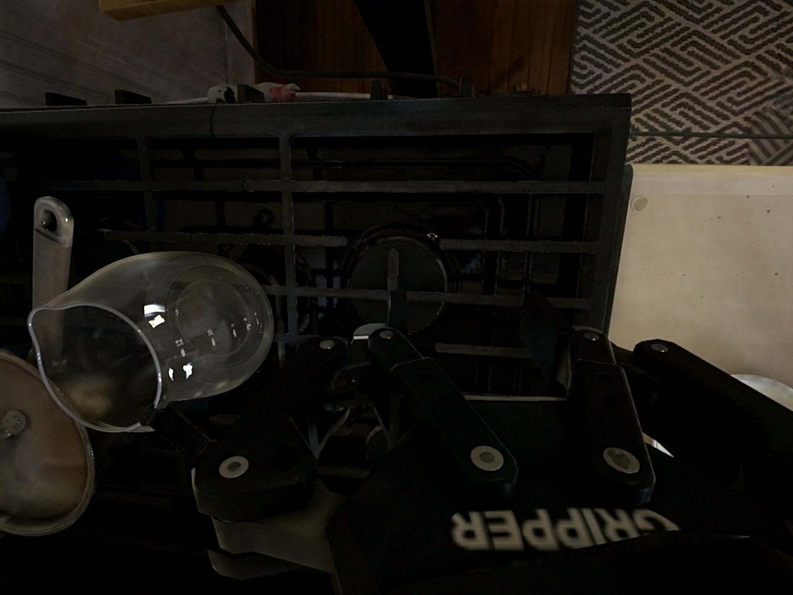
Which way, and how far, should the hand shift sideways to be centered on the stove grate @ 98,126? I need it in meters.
0.325 m to the left
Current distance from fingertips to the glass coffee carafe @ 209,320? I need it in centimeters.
21.3 cm
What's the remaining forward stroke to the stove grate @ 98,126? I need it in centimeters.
26.2 cm
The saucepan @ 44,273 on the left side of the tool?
yes
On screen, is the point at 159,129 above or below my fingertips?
above
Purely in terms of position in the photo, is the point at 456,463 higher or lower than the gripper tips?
lower
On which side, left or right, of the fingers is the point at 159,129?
left
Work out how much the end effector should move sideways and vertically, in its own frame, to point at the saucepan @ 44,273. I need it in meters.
0.305 m to the left; 0.031 m down
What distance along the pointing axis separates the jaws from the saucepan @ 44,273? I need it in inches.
5.1 in
